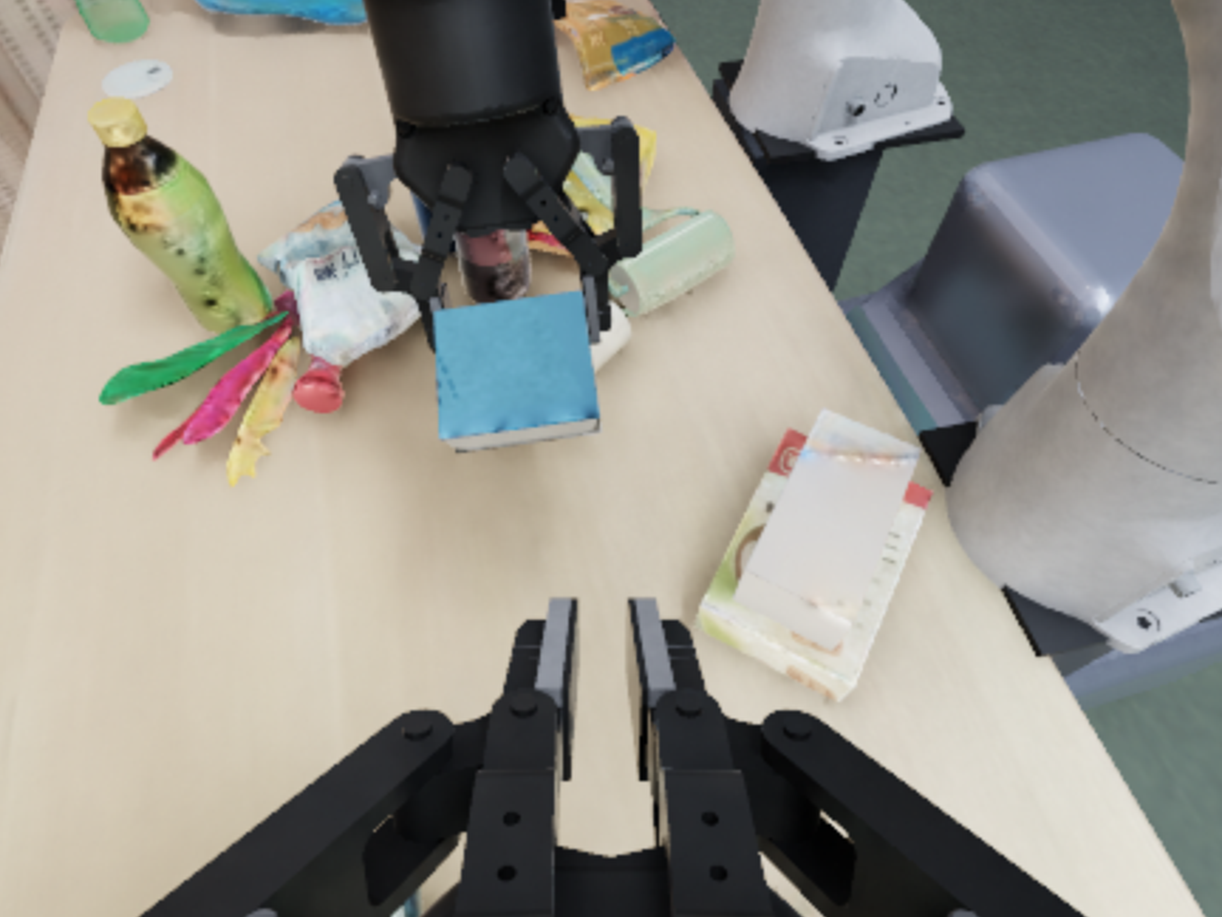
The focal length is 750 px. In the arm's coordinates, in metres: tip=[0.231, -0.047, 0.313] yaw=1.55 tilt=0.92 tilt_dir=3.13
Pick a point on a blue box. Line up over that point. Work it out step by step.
Blue box: pixel (487, 372)
Where the gripper would land: (602, 818)
Error right in the image ≈ -0.049 m
Error up in the image ≈ 0.151 m
Image right, in the arm's axes = (cos(yaw), sin(yaw)) = (cos(1.55), sin(1.55)) = (0.021, 1.000)
Image up, in the arm's axes = (-sin(yaw), cos(yaw)) = (-1.000, 0.021)
Move = error right × image right + error up × image up = -0.049 × (0.021, 1.000) + 0.151 × (-1.000, 0.021) = (-0.152, -0.046) m
Goal = tip + move = (0.231, -0.047) + (-0.152, -0.046) = (0.079, -0.093) m
Length of the move = √((-0.152)² + (-0.046)²) = 0.159 m
Lined up before moving (within 0.02 m)? 0.159 ≥ 0.02, so no
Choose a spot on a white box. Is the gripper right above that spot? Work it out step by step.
White box: pixel (835, 508)
Where the gripper would land: (602, 818)
Error right in the image ≈ 0.136 m
Error up in the image ≈ 0.153 m
Image right, in the arm's axes = (cos(yaw), sin(yaw)) = (cos(1.55), sin(1.55)) = (0.021, 1.000)
Image up, in the arm's axes = (-sin(yaw), cos(yaw)) = (-1.000, 0.021)
Move = error right × image right + error up × image up = 0.136 × (0.021, 1.000) + 0.153 × (-1.000, 0.021) = (-0.150, 0.139) m
Goal = tip + move = (0.231, -0.047) + (-0.150, 0.139) = (0.081, 0.092) m
Length of the move = √((-0.150)² + 0.139²) = 0.205 m
Lined up (within 0.02 m)? 0.205 ≥ 0.02, so no
